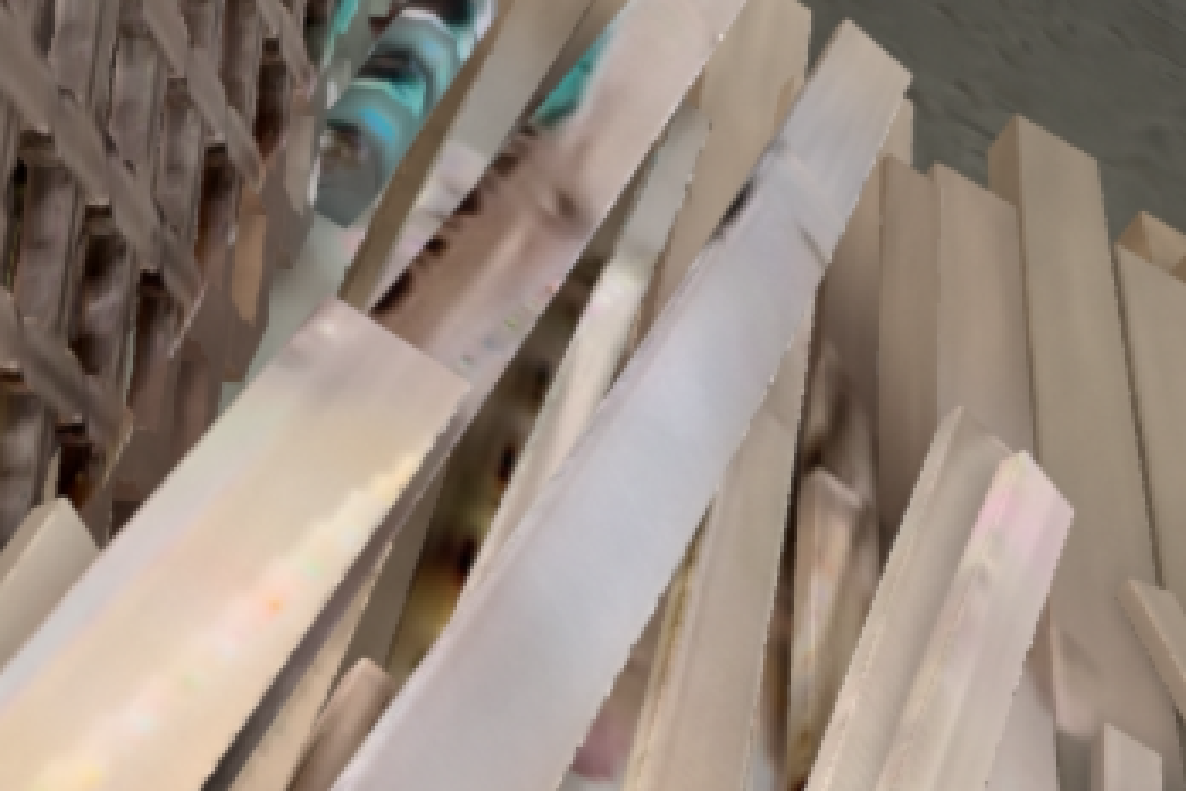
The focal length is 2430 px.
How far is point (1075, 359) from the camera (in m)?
0.891
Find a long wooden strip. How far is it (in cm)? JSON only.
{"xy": [325, 475], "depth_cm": 46.1}
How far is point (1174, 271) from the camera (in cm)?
106.6
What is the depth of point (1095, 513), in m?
0.799
